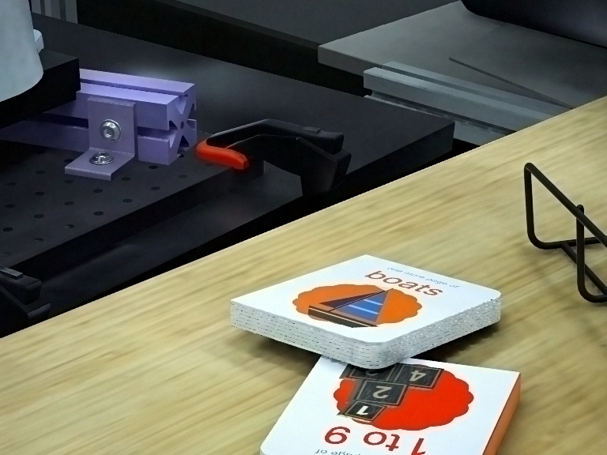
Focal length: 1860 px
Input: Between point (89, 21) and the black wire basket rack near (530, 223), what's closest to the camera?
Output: the black wire basket rack near (530, 223)
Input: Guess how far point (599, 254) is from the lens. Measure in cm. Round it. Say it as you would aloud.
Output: ninety-six centimetres
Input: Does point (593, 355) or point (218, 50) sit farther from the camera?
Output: point (218, 50)
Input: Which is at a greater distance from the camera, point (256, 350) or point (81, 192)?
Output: point (81, 192)
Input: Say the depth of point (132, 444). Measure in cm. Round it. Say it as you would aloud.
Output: seventy-nine centimetres
